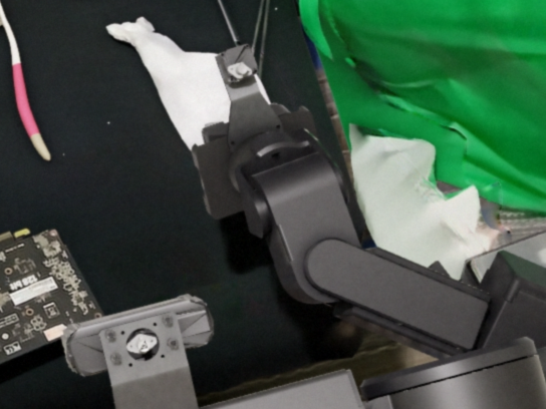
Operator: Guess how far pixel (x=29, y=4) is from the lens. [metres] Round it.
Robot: Estimated at 2.3 meters.
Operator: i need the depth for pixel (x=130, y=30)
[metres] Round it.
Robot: Around 2.3 meters.
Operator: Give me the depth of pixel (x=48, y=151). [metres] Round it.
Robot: Maybe 2.2 meters.
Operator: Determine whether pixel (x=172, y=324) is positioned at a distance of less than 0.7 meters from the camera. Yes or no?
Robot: no
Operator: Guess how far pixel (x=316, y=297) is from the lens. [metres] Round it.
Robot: It's 1.9 meters away.
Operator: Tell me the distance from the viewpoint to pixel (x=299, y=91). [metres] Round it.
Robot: Around 2.3 meters.
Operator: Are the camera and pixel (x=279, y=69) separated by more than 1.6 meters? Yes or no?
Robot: yes
